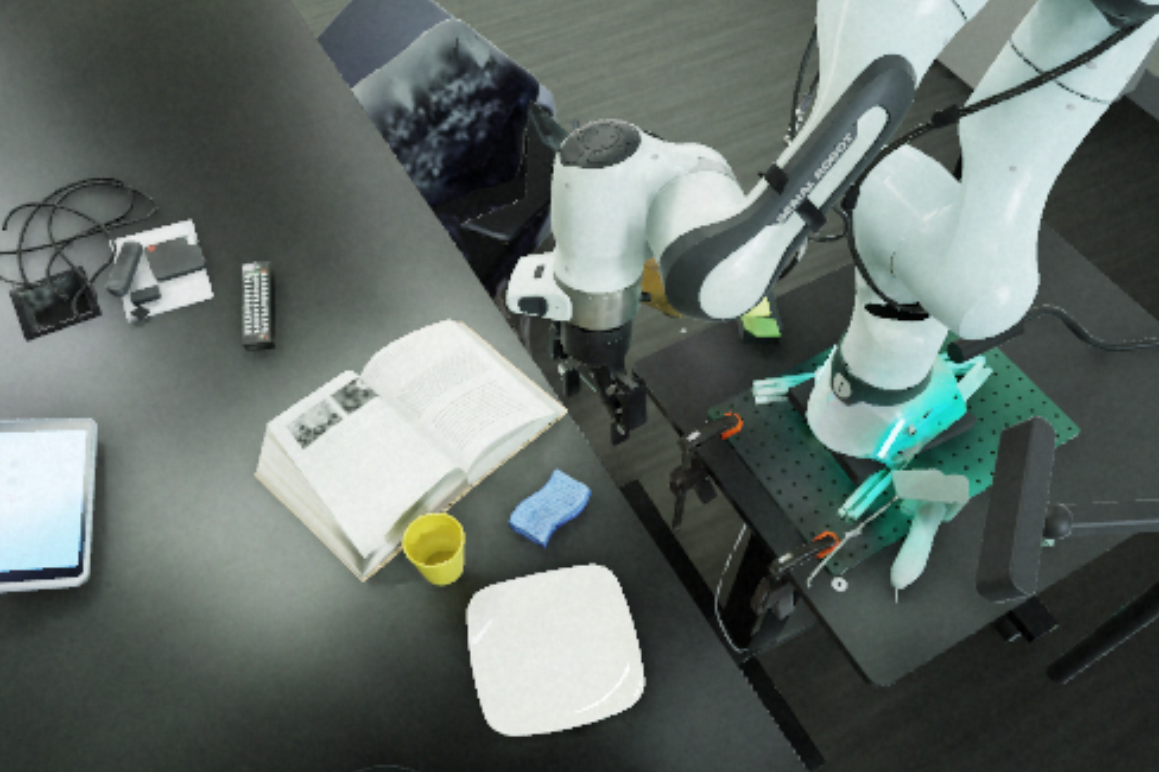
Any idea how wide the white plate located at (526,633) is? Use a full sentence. In reality, the white plate located at (526,633) is 8.3 inches wide.
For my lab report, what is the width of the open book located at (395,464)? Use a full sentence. In reality, the open book located at (395,464) is 9.8 inches wide.
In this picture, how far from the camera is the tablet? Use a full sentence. From the look of it, the tablet is 46.3 inches from the camera.
